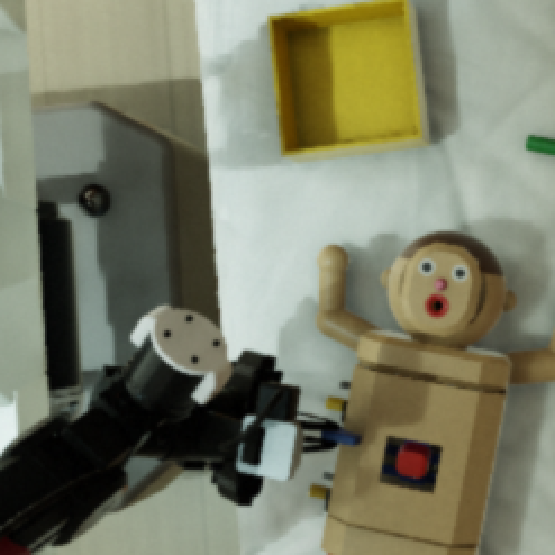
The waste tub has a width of 5 in.
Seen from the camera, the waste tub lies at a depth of 42 in.
